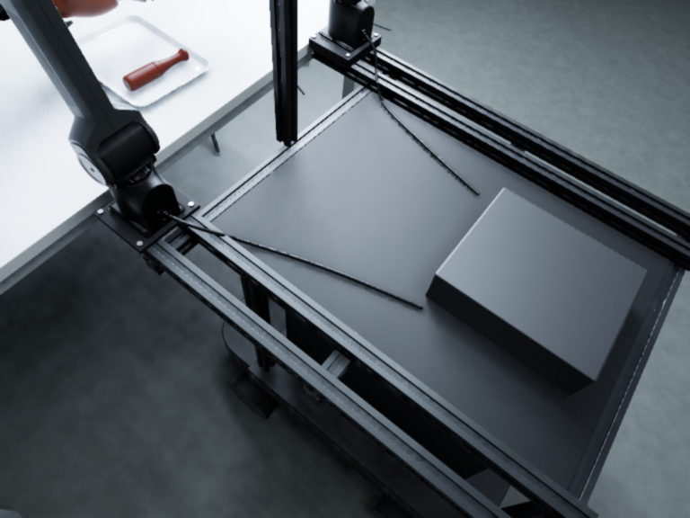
Is the reddish-brown pestle at column 133, row 84 farther from the camera than point column 385, row 491?
(1) No
(2) Yes
Answer:
1
Depth reading at point column 437, row 144?
(1) 0.62 m
(2) 0.95 m
Answer:
2
Give me the depth of point column 30, row 470.
(1) 1.98 m
(2) 0.75 m
(3) 1.22 m
(4) 3.23 m
Answer:
3
Which of these two is further from the camera: point column 45, row 285, point column 589, row 502?
(1) point column 589, row 502
(2) point column 45, row 285
Answer:
2
How far away from the viewer does point column 98, row 497 sit?
(1) 1.20 m
(2) 2.21 m
Answer:
1
